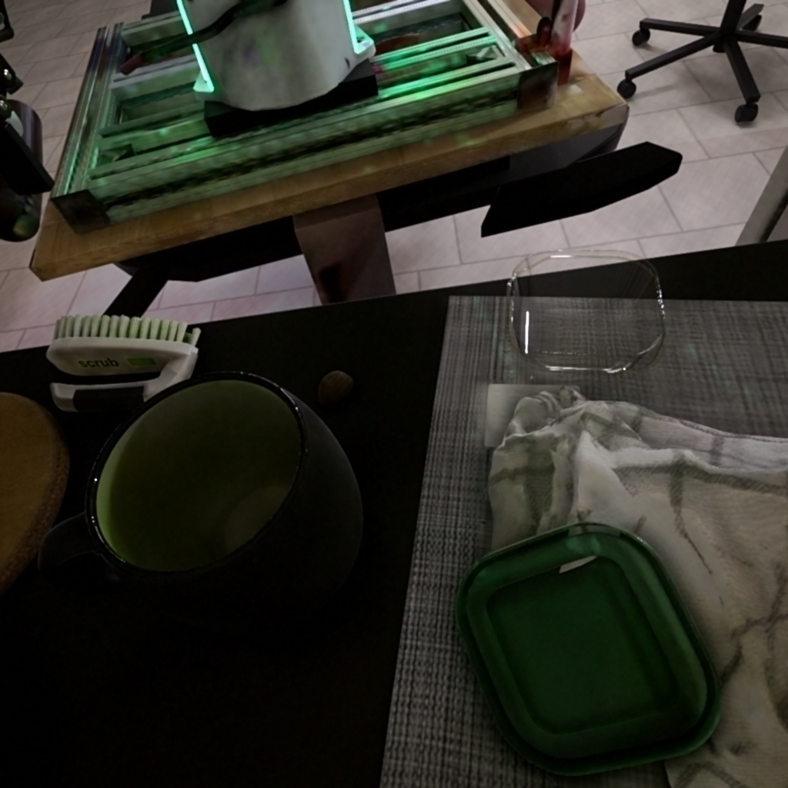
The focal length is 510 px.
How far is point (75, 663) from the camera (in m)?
0.265
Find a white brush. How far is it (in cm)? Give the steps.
Pixel: (93, 341)
Opposite edges: (52, 362), (194, 364)
Size in the image = sqrt((194 - 52)^2 + (364 - 362)^2) = 142 px
True size: about 10.5 cm
Distance = focal length * true size / size in the image = 510 * 10.5 / 142 = 37.7 cm
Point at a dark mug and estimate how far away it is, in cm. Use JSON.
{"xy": [206, 470], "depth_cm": 27.1}
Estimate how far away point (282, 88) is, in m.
0.467
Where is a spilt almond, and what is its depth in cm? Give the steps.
Pixel: (332, 388)
Opposite edges: (318, 387), (351, 387)
Size in the image = 351 - 318 = 33 px
True size: about 2.2 cm
Distance = focal length * true size / size in the image = 510 * 2.2 / 33 = 34.0 cm
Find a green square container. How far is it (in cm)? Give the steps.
Pixel: (616, 626)
Opposite edges: (484, 695), (689, 612)
Size in the image = sqrt((689 - 484)^2 + (695 - 612)^2) = 221 px
True size: about 9.1 cm
Distance = focal length * true size / size in the image = 510 * 9.1 / 221 = 21.0 cm
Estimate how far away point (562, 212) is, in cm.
64.0
